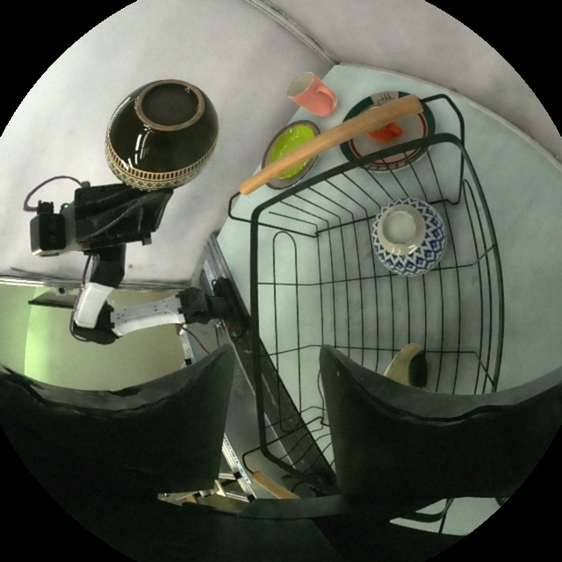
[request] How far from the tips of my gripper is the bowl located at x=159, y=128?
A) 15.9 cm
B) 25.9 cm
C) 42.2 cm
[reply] A
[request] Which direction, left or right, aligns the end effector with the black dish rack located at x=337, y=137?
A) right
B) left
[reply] A
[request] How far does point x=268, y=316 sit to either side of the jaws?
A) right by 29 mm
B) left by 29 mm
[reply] B
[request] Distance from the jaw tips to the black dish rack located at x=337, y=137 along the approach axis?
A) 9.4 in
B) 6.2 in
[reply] B
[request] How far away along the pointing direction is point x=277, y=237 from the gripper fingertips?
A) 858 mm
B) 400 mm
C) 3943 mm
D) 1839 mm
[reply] B
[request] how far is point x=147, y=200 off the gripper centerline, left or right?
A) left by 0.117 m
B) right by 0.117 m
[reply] A
